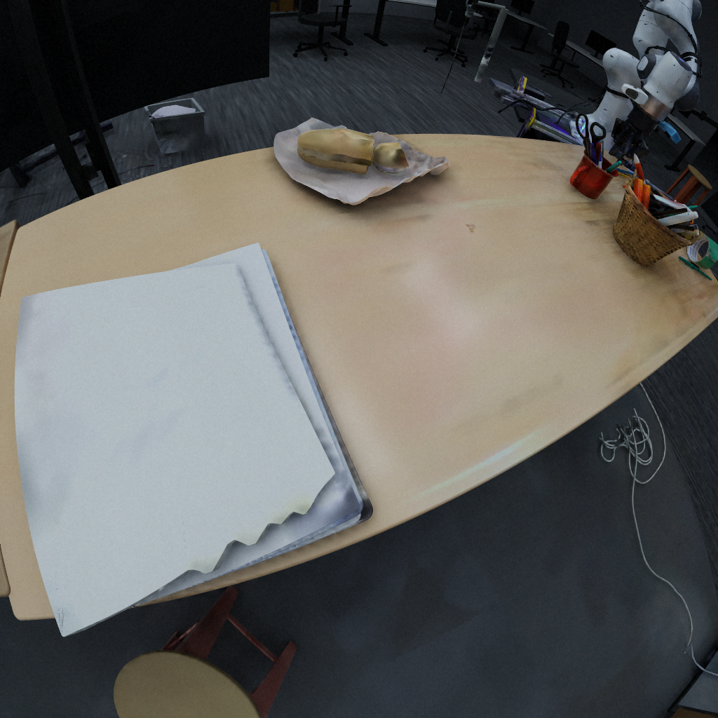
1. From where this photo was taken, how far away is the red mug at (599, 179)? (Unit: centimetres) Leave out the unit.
58.4
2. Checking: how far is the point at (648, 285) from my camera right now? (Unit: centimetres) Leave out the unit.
54.0
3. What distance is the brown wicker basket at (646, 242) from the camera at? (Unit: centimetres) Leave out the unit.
50.7
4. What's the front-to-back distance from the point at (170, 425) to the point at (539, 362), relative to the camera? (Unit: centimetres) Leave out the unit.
14.3
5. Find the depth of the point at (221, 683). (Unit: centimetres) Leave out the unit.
48.5
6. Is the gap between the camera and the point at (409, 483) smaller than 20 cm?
no
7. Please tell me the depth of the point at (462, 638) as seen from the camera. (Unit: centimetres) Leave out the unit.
105.9
